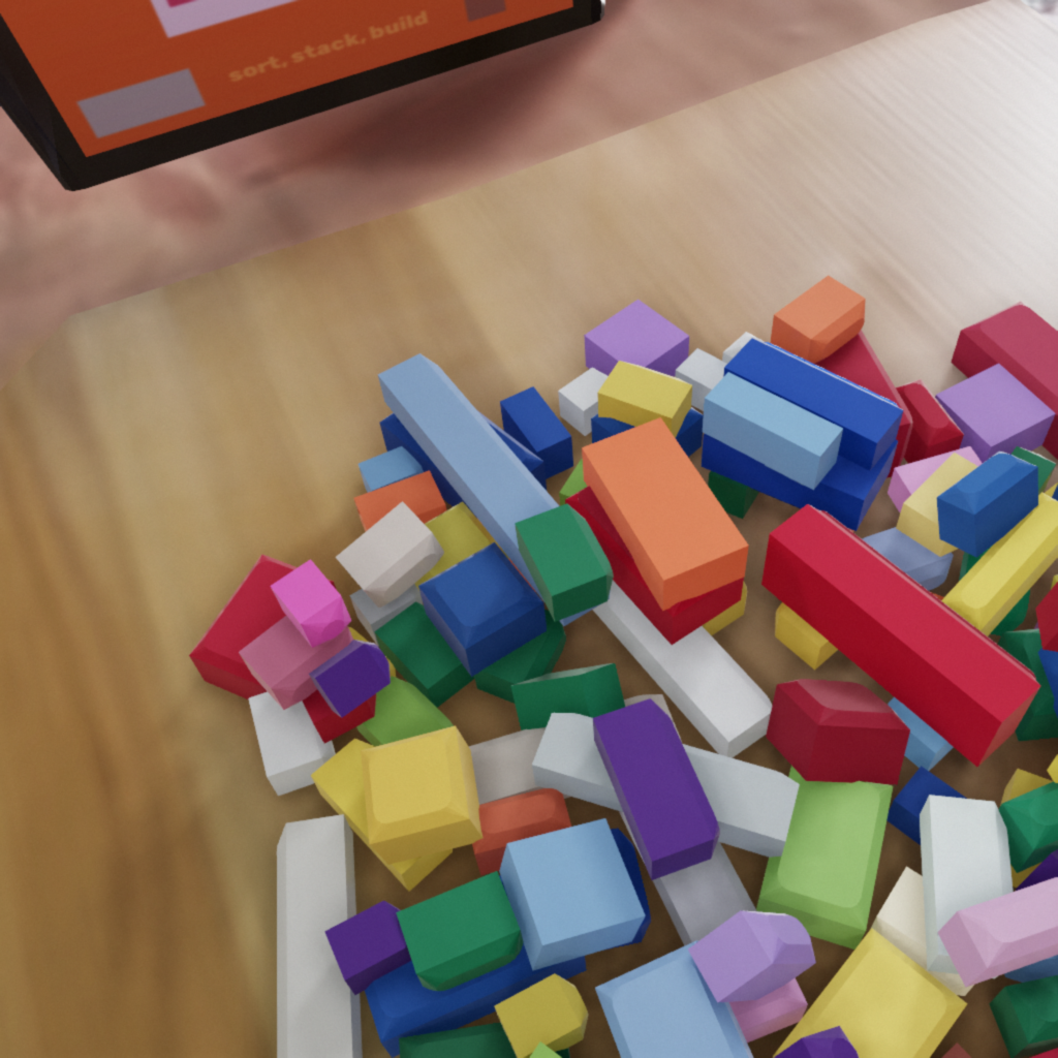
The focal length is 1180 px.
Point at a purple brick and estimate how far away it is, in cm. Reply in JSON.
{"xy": [636, 736], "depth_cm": 18.0}
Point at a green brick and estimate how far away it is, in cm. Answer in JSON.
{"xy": [470, 930], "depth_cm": 17.2}
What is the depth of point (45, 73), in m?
0.29
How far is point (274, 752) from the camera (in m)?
0.20
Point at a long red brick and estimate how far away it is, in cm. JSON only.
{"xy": [871, 596], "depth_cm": 19.4}
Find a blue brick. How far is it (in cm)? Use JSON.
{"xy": [488, 614], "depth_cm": 20.2}
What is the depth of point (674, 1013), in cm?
16.1
